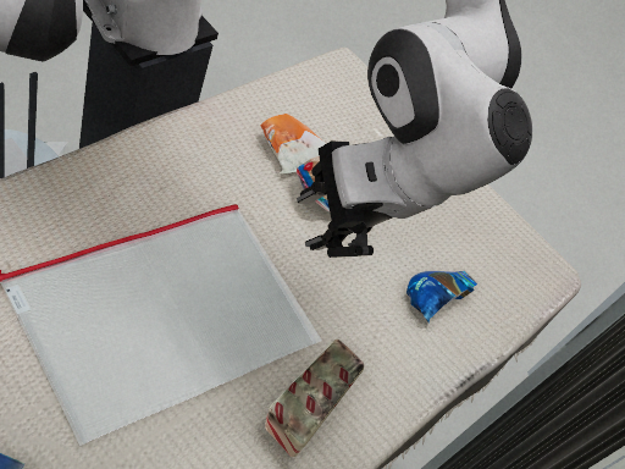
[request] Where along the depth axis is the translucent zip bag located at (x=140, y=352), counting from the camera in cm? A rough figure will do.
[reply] 94 centimetres.
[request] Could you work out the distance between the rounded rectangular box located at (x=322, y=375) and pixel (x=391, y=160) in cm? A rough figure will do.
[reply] 29 centimetres.
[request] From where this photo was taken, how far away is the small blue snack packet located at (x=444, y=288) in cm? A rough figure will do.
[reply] 110 centimetres.
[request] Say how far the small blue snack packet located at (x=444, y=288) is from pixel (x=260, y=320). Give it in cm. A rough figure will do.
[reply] 27 centimetres.
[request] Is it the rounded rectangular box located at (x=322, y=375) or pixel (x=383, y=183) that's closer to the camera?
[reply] Pixel (x=383, y=183).
